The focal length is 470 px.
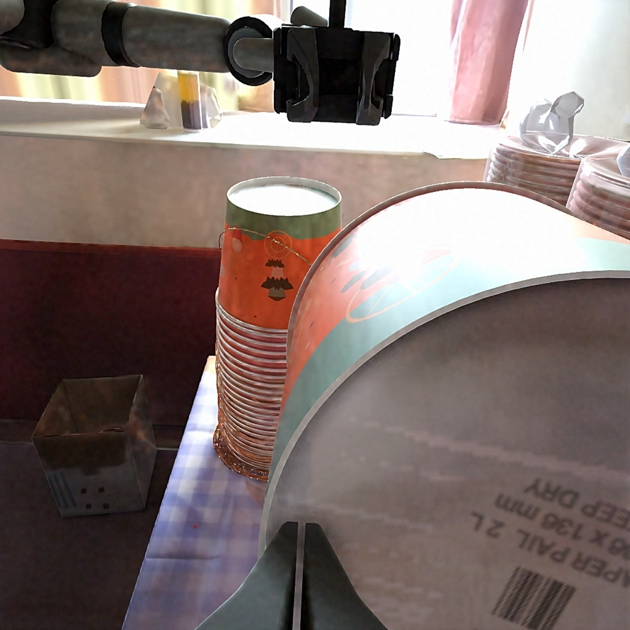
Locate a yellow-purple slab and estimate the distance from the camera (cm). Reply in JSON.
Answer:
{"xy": [192, 101], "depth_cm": 121.7}

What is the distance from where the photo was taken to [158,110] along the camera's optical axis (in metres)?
1.222

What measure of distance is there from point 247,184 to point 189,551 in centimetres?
44.0

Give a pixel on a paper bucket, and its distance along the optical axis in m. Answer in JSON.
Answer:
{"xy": [293, 224], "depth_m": 0.492}

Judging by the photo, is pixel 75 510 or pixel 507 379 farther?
pixel 75 510

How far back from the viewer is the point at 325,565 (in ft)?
0.270

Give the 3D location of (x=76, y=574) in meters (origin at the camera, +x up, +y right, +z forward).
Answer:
(-0.683, -0.627, 1.247)

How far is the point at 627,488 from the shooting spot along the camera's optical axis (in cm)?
9.9

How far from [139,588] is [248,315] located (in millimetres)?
318

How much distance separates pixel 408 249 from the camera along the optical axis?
0.437ft

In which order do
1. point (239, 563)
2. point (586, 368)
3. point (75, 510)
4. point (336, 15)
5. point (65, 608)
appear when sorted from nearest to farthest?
point (586, 368)
point (336, 15)
point (239, 563)
point (65, 608)
point (75, 510)

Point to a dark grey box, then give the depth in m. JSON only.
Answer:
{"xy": [103, 478], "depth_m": 1.331}

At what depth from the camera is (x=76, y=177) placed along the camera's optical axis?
1.191 metres

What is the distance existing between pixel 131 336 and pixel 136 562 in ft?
2.049

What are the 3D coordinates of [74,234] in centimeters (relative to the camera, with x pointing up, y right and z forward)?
(21.6, -64.2, 126.8)

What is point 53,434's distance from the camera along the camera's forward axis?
1.345 meters

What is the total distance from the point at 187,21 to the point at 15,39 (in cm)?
18.8

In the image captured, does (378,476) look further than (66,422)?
No

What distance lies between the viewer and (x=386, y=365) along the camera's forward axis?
0.099m

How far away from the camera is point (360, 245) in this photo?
0.176m
